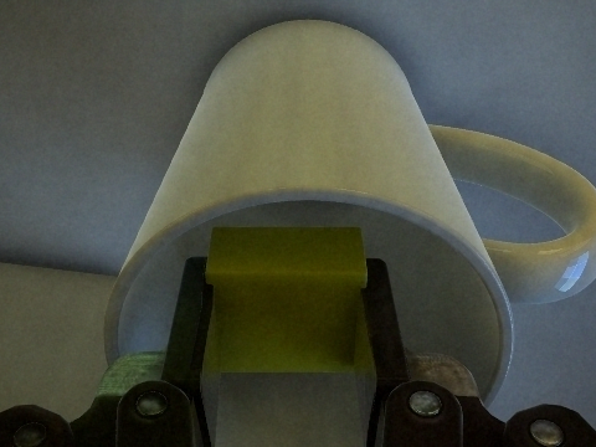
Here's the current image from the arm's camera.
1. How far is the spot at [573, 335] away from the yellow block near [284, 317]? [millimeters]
178 mm
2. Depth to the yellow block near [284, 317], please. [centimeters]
Somewhere near 15.2 cm.
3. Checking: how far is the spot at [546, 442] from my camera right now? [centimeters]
Roughly 11.4 cm.
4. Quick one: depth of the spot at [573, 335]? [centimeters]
It's roughly 29.0 cm from the lens.
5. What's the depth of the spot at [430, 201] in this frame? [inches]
5.3 in from the camera.
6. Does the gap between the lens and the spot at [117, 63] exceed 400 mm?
no
